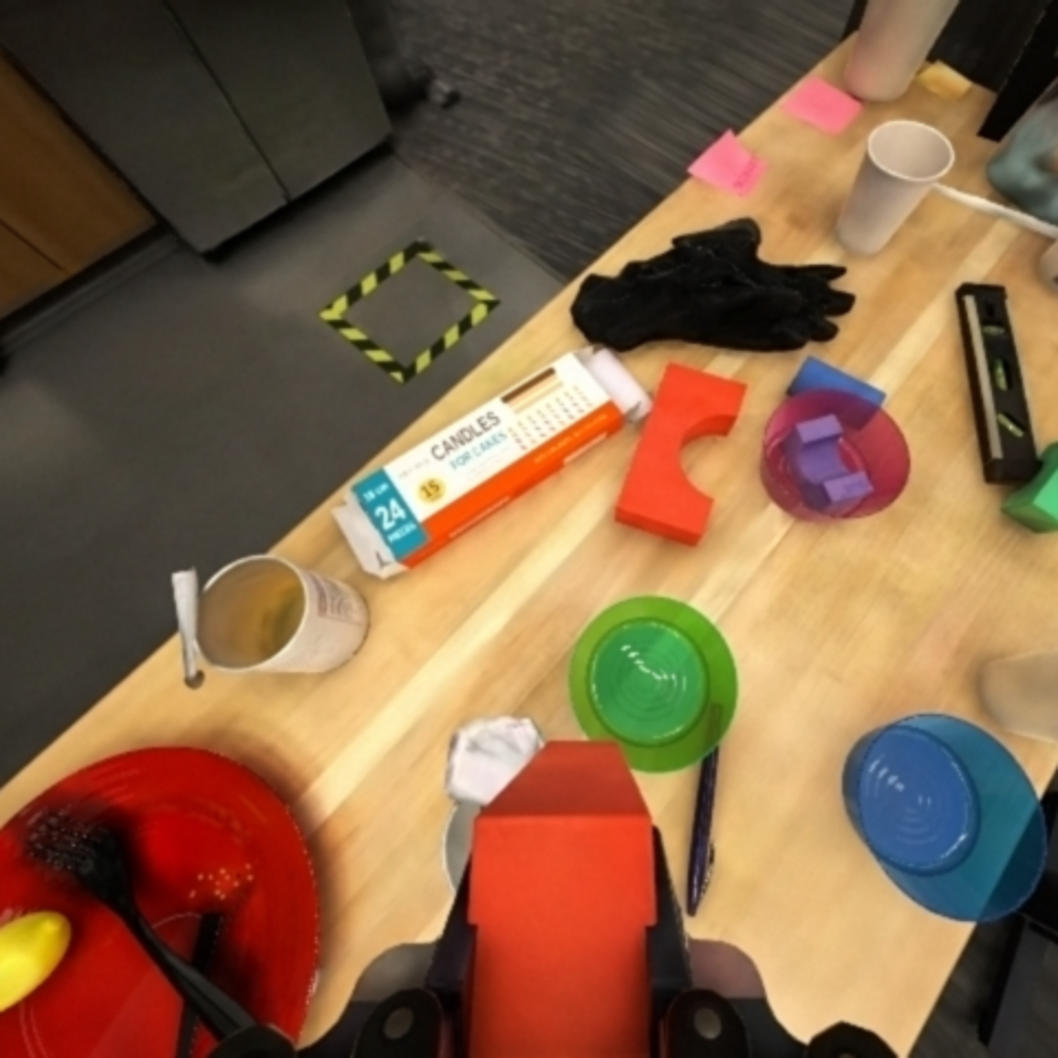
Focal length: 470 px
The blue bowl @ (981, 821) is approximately 117 millimetres in width.
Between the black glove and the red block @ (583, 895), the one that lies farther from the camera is the black glove.
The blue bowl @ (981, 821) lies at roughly 338 millimetres from the camera.
